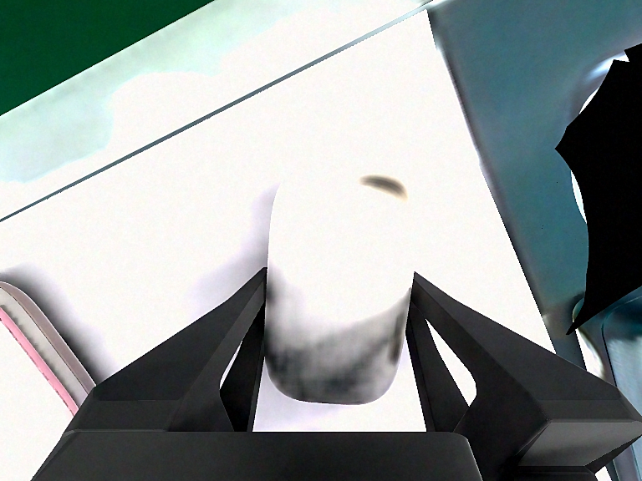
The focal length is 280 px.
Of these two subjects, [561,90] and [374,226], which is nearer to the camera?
[374,226]

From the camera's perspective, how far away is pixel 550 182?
0.143 metres

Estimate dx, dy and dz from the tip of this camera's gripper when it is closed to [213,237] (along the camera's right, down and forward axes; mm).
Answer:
(-63, -18, 20)

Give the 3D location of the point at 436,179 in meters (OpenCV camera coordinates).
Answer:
(0.058, -0.031, 0.141)

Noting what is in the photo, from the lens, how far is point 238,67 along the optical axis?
132 millimetres

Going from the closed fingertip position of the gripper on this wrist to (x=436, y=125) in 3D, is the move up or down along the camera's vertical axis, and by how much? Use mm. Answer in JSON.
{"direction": "up", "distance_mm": 73}

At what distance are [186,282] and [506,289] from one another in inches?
6.79

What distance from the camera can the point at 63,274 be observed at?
0.150 metres

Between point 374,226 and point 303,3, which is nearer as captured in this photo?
point 374,226

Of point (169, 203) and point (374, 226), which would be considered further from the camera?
point (169, 203)

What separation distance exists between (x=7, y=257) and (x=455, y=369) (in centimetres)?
25.1

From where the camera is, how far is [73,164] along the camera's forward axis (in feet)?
0.461

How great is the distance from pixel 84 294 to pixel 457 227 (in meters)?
0.202

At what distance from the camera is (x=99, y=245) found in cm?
14.8

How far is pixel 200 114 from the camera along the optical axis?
0.447 feet

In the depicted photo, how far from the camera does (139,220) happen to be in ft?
0.476

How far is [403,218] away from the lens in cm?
9.6

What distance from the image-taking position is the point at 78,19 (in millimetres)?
134

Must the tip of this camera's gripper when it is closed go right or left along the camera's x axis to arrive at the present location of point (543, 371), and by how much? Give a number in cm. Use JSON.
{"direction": "right", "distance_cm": 4.0}

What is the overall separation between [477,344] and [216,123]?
13.9cm

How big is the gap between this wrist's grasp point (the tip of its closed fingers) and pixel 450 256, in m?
0.066

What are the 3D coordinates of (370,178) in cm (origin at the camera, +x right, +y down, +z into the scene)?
(1.7, -2.1, 9.6)

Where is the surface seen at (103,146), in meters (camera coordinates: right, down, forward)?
(-0.108, -0.047, 0.139)

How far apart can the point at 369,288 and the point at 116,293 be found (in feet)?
0.457

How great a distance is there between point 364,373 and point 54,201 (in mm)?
172
